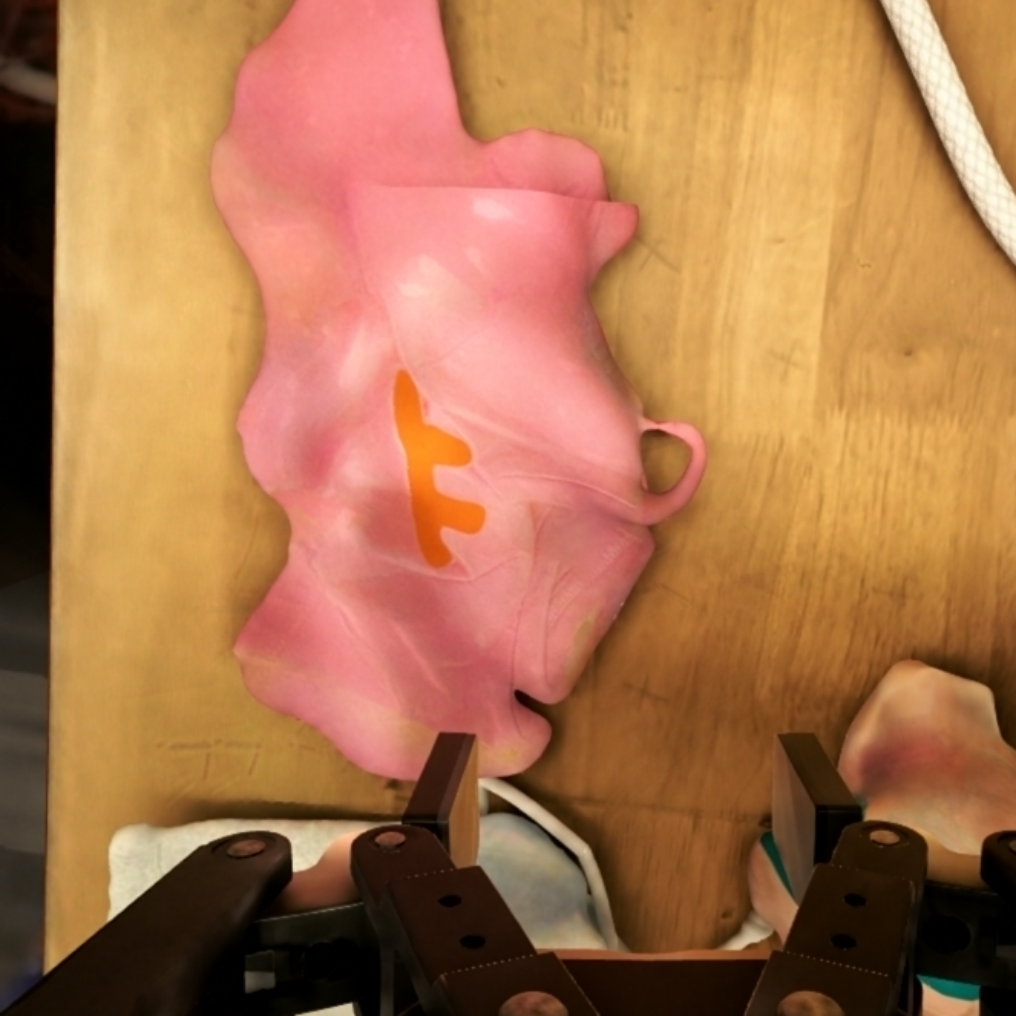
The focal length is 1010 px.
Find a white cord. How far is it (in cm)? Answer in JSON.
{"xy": [483, 797], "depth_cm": 40.8}
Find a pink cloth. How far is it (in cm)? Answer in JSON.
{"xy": [362, 195], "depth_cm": 34.3}
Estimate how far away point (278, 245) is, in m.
0.359
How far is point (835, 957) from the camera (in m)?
0.104
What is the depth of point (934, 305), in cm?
37.9
